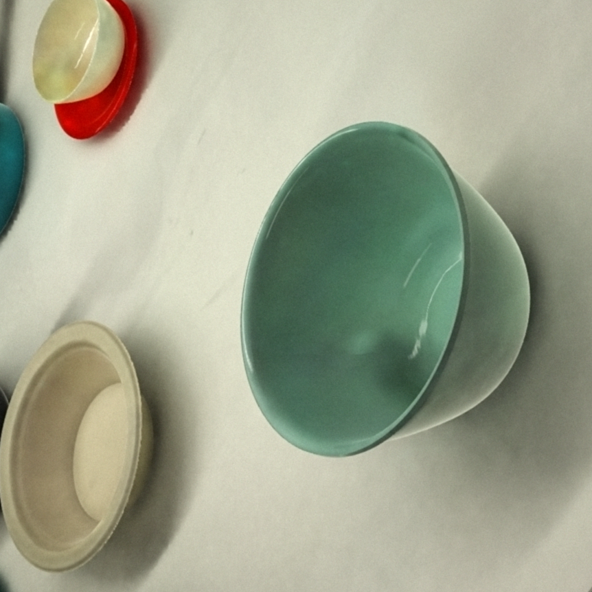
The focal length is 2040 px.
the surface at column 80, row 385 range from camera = 1.32 meters
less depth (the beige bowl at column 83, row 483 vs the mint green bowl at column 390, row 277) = the mint green bowl
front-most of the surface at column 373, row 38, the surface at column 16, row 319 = the surface at column 373, row 38
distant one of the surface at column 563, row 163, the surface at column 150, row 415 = the surface at column 150, row 415
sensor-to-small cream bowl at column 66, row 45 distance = 1.39 meters
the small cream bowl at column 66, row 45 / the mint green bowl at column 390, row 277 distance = 0.40 meters
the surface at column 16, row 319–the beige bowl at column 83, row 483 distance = 0.16 meters
